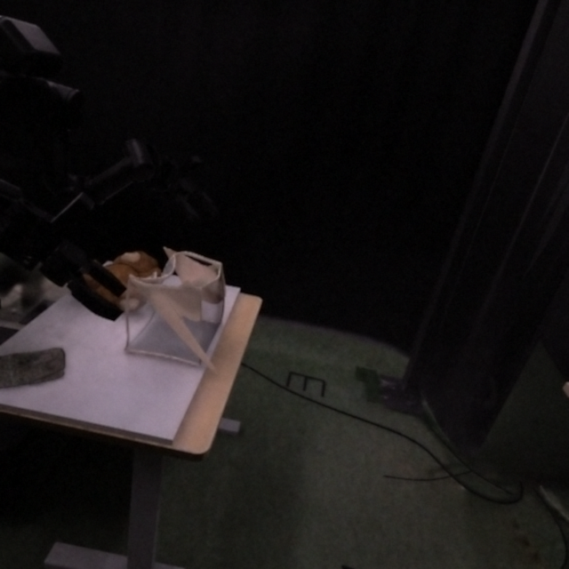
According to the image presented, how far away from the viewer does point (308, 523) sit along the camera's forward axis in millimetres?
1557

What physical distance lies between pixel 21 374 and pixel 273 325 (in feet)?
5.88

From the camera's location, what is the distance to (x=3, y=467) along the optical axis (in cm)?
122.5

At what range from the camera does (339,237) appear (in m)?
2.20

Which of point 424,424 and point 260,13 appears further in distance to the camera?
point 424,424

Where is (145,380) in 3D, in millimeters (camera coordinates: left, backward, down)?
(347, -1121, 241)

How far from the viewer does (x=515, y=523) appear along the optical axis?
172.6cm

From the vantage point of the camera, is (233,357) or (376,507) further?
(376,507)

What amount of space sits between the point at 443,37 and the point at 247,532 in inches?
77.99

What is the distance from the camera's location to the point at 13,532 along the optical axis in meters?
1.34

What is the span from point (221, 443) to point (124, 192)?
1.32 m

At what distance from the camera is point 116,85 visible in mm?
2071

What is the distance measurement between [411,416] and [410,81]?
1.54 meters

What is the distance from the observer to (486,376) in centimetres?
180.4

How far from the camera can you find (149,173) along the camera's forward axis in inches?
57.89

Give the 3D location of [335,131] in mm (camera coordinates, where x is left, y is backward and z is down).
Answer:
(-227, -1998, -682)

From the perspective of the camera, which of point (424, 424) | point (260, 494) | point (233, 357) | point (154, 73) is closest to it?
point (233, 357)
